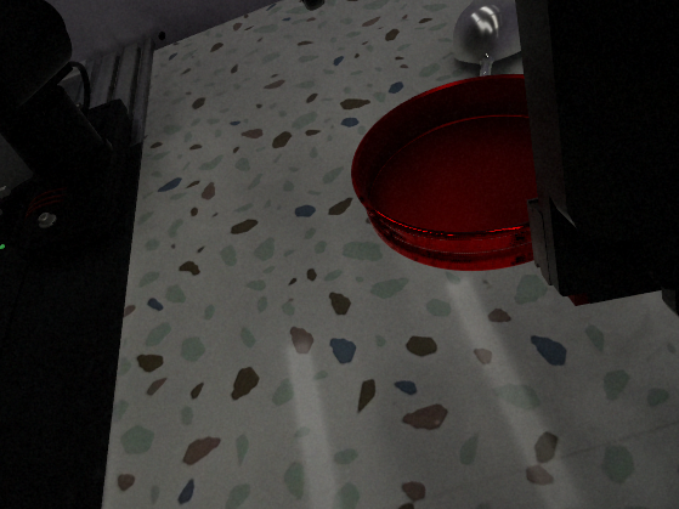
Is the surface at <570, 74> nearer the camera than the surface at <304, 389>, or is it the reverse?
the surface at <570, 74>
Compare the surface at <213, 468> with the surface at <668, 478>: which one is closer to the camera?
the surface at <668, 478>
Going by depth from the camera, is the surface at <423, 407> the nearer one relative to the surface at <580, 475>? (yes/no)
no
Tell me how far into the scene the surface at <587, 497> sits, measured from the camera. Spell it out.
twenty-one centimetres
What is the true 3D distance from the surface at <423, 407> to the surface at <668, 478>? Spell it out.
ten centimetres
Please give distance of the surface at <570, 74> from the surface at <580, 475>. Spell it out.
twenty-two centimetres
